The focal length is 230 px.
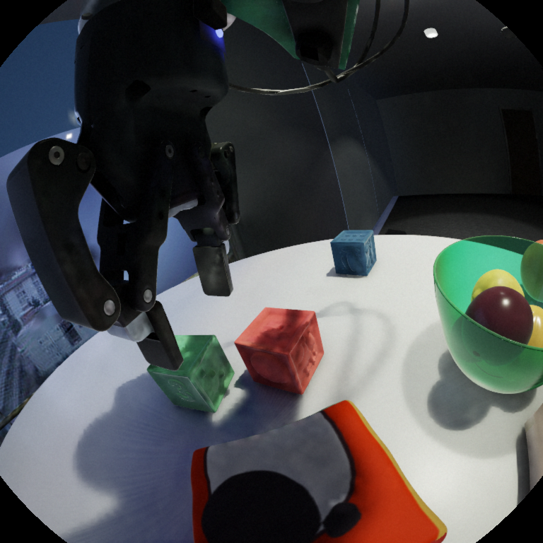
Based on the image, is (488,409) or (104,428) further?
(104,428)

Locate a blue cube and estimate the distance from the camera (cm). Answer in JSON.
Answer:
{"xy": [346, 258], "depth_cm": 33.8}

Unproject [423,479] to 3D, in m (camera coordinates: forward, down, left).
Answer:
(0.081, 0.128, -0.094)

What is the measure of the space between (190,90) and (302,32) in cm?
6.9

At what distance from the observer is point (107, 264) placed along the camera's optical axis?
78 millimetres

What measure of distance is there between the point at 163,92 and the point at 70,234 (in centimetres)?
6.3

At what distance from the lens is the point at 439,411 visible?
119 millimetres

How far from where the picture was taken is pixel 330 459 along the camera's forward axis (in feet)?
0.206

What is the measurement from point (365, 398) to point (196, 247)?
0.171 metres

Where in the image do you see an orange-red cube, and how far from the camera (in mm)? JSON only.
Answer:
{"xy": [278, 361], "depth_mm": 174}

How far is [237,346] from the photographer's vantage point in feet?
0.623

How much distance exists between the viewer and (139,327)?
79 millimetres

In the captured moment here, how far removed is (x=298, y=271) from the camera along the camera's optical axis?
412mm

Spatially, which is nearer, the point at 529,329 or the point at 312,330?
the point at 529,329

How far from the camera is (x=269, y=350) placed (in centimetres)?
16.9

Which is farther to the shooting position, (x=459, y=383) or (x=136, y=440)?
(x=136, y=440)

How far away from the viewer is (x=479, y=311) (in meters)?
0.096

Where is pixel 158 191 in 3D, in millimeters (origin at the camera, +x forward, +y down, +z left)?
(76, -30, 42)

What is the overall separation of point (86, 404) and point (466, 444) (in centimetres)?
40.6
